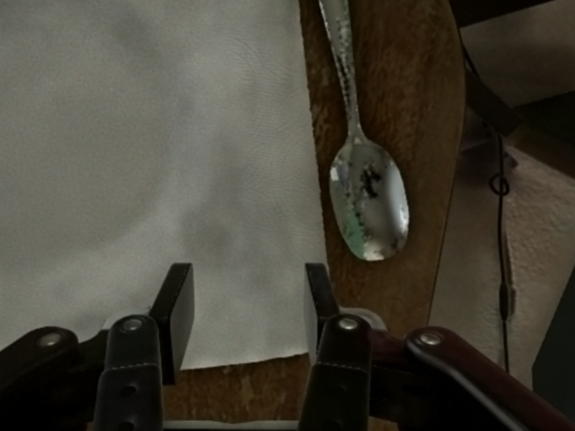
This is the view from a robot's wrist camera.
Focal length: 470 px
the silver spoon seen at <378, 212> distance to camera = 0.256 meters.
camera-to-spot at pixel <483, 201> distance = 1.091 meters.
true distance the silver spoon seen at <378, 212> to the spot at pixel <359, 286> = 0.049 meters.
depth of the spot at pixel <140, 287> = 0.263 meters.
